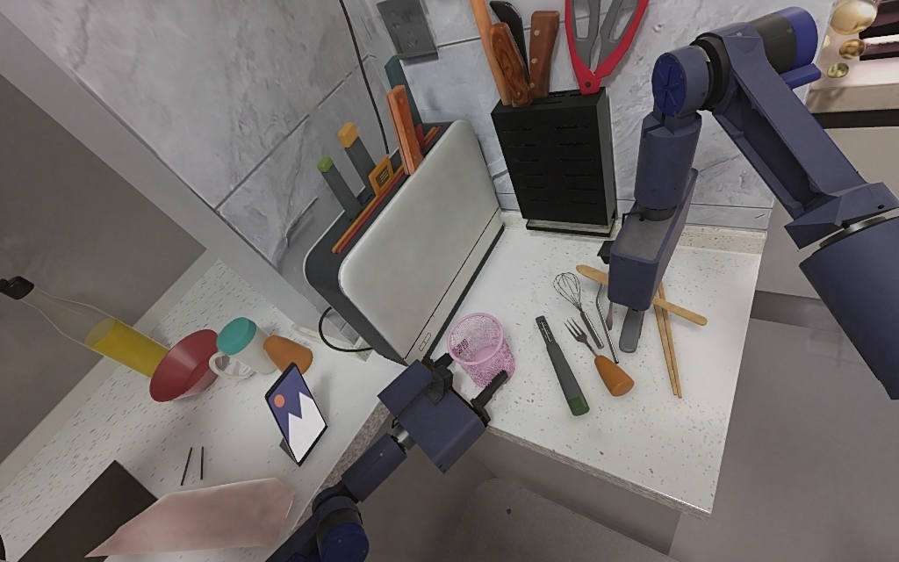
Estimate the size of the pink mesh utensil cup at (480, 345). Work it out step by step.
Physical size ≈ 12.0 cm
Opposite edges: (458, 320), (510, 378)
Size in pixels = √((510 - 458)² + (378 - 320)²) = 78 px
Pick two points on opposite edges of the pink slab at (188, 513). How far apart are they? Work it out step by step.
Physical size ≈ 9.5 cm
Opposite edges: (187, 491), (191, 550)
Size in pixels = √((191 - 187)² + (550 - 491)²) = 59 px
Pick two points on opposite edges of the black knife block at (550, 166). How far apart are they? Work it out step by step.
Physical size ≈ 15.6 cm
Opposite edges: (507, 170), (610, 161)
Size in pixels = √((610 - 507)² + (170 - 161)²) = 103 px
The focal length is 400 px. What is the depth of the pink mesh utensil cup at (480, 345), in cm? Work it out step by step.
Distance = focal length · physical size / size in pixels = 400 · 12.0 / 78 = 61.5 cm
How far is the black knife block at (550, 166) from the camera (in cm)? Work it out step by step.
Distance = focal length · physical size / size in pixels = 400 · 15.6 / 103 = 60.6 cm
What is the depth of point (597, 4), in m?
0.43
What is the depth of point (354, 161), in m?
0.55
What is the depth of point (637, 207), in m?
0.42
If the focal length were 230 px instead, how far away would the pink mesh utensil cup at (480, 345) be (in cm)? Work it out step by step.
Distance = focal length · physical size / size in pixels = 230 · 12.0 / 78 = 35.4 cm
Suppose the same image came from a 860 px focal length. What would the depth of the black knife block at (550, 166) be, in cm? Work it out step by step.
Distance = focal length · physical size / size in pixels = 860 · 15.6 / 103 = 130.3 cm
